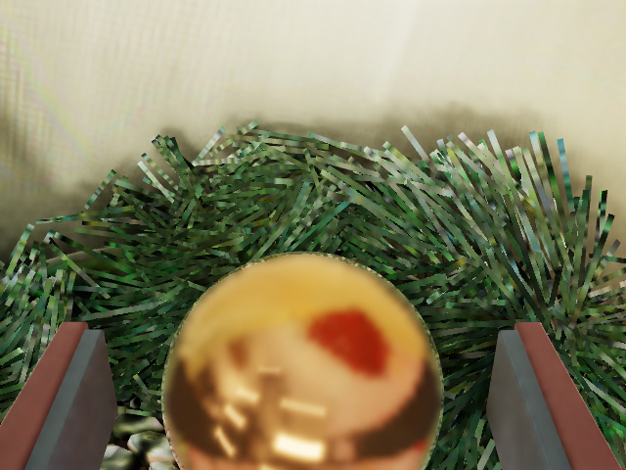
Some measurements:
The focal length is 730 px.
Prompt: From the camera's point of view, is the spot at pixel 306,43 or the spot at pixel 7,236 farther away?
Response: It's the spot at pixel 7,236.

Prompt: How far off is the spot at pixel 437,188 from whoever took this picture?
Response: Around 14.9 centimeters.

Prompt: Give an estimate of the distance between the spot at pixel 437,188 and the spot at pixel 5,455.
Response: It comes to 9.2 centimeters.

Prompt: Judging by depth only, is the spot at pixel 201,18 nearer to the viewer than the spot at pixel 426,433?
Response: no

Prompt: how far away is the spot at pixel 5,455 from the camera in this shot
Response: About 9.9 centimeters.

Prompt: does the spot at pixel 487,433 exceed 30 centimeters in distance from the camera
Response: no

